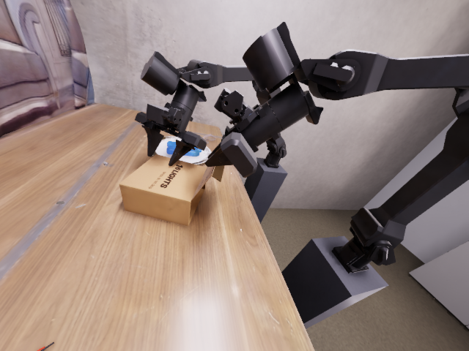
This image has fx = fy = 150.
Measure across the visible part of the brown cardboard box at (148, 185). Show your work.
Physical span: about 20.8 cm
Opposite edges: (120, 181), (202, 195)
Span in pixels = sqrt((202 - 120)^2 + (195 - 181)^2) = 83 px
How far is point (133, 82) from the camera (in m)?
0.87
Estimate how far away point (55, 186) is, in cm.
35.8
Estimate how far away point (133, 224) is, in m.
0.33
